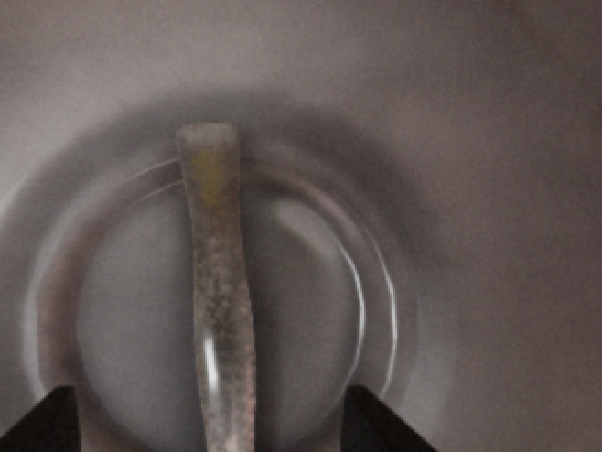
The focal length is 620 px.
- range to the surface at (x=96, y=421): 0.176 m
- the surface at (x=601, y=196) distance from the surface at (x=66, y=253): 0.152 m
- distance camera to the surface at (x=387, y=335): 0.186 m
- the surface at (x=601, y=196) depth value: 0.190 m
